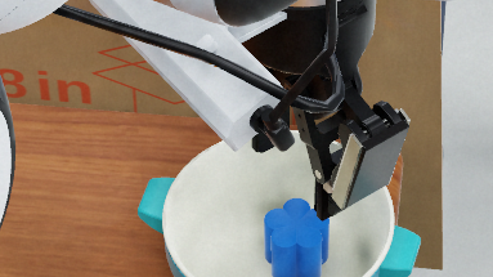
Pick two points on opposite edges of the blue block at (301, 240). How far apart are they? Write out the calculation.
Physical size ≈ 3.8 cm
Endpoints: (263, 240), (329, 240)
Apparent size = 329 - 263 = 66 px
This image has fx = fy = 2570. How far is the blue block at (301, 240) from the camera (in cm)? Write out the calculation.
Distance from the camera = focal length · physical size / apparent size = 2570 · 3.8 / 66 = 148.0 cm
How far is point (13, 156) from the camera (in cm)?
85.4
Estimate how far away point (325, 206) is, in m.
1.43
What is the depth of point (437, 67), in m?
1.54
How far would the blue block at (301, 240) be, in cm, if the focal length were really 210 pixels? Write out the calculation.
Distance from the camera = focal length · physical size / apparent size = 210 · 3.8 / 66 = 12.1 cm
